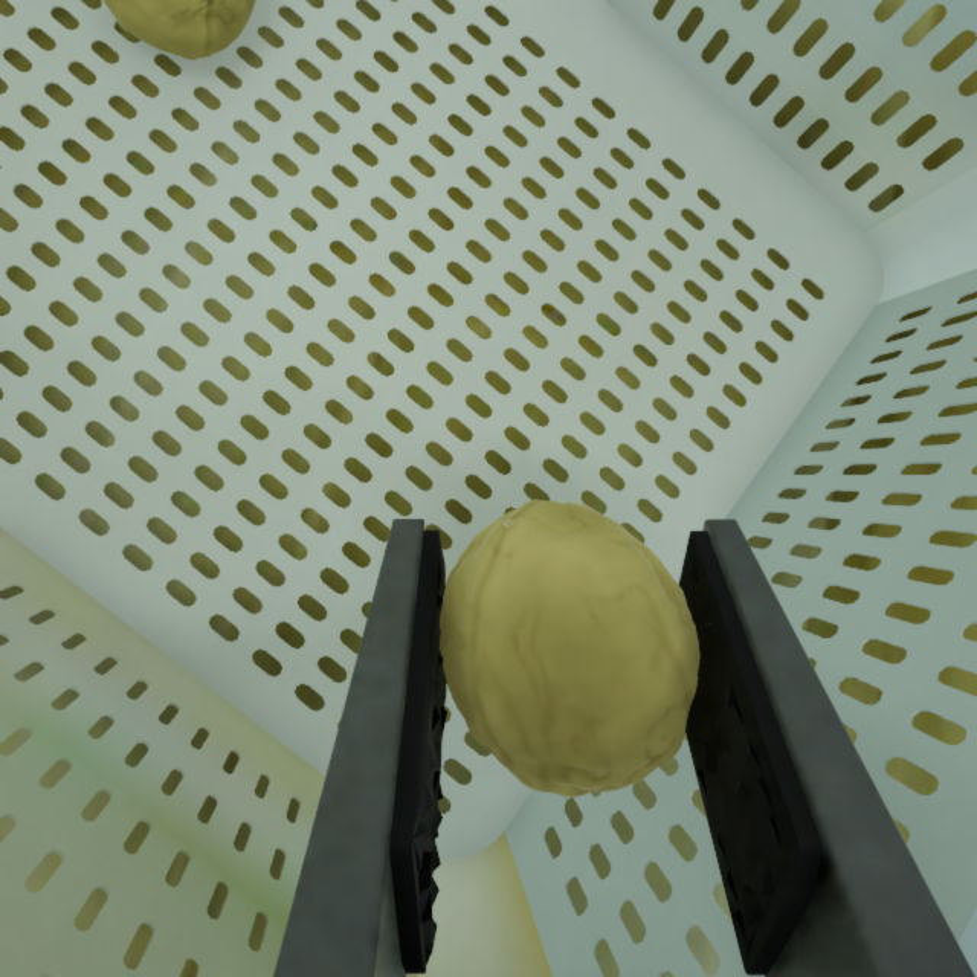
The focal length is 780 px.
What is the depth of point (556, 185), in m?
0.20
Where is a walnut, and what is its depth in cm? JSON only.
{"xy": [603, 670], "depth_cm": 8.0}
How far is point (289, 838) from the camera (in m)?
0.14
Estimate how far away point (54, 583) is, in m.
0.16
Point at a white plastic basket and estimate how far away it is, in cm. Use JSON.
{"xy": [608, 49], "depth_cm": 20.5}
